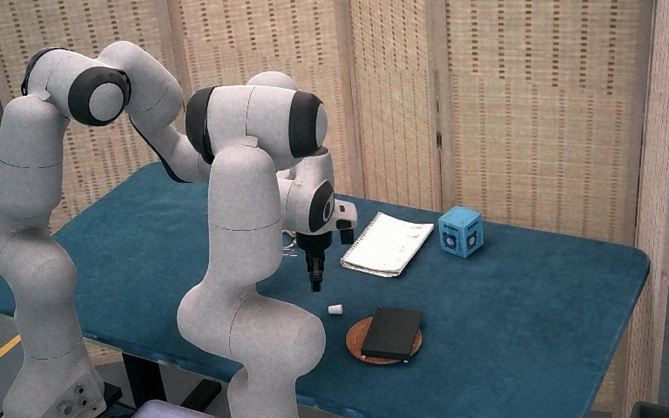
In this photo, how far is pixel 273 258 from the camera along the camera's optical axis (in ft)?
5.037

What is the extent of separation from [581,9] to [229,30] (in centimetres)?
100.2

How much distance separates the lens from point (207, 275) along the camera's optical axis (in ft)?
5.155

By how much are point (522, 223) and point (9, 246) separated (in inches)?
53.05

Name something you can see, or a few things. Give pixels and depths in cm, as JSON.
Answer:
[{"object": "brown round woven trivet", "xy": [356, 339], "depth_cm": 211.2}, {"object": "blue box", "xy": [465, 236], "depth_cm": 231.3}, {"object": "flat box", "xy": [378, 342], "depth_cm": 206.5}, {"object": "white spiral notebook", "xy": [404, 240], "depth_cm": 240.7}]

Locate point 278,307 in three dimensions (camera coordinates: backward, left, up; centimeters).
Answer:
(-156.8, 8.6, -15.1)

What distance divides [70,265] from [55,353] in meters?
0.217

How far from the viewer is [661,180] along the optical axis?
2.094 meters

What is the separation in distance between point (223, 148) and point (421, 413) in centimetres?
69.9

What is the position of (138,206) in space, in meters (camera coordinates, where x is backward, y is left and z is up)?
(-2.685, 0.514, 0.006)

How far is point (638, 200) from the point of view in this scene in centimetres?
249.1

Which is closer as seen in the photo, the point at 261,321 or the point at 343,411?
the point at 261,321

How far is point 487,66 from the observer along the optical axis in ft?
8.046

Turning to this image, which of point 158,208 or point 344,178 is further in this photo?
point 344,178

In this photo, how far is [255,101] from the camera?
1523mm

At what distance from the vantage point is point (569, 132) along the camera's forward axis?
2.480 m

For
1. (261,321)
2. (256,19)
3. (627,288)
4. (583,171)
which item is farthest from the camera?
(256,19)

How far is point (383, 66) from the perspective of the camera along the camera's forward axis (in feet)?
9.048
